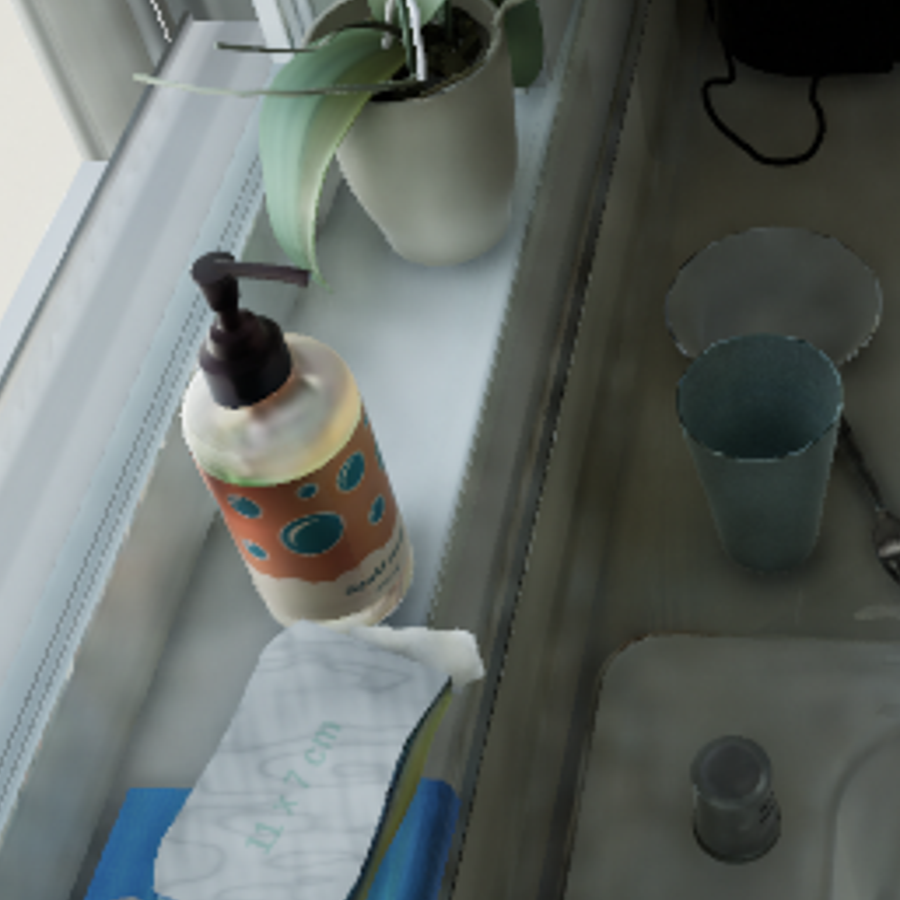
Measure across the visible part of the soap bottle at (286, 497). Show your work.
Actual size ≈ 5.9 cm
Edges: (227, 524), (380, 456)
Apparent size = sqrt((380 - 227)^2 + (524 - 456)^2) = 167 px
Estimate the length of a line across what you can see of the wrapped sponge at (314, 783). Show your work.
Actual size ≈ 7.0 cm
Edges: (224, 737), (399, 826)
Apparent size = sqrt((399 - 224)^2 + (826 - 737)^2) = 196 px
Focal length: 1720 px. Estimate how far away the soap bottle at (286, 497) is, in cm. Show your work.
Depth = focal length * actual size / apparent size = 1720 * 5.9 / 167 = 60.8 cm
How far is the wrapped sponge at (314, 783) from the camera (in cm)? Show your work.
Depth = focal length * actual size / apparent size = 1720 * 7.0 / 196 = 61.4 cm
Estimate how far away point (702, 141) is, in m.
1.234
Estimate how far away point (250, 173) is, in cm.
75.8
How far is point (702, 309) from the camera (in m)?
1.109
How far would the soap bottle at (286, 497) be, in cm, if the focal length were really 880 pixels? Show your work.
Depth = focal length * actual size / apparent size = 880 * 5.9 / 167 = 31.1 cm
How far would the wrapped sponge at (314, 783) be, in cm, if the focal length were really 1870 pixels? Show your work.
Depth = focal length * actual size / apparent size = 1870 * 7.0 / 196 = 66.8 cm
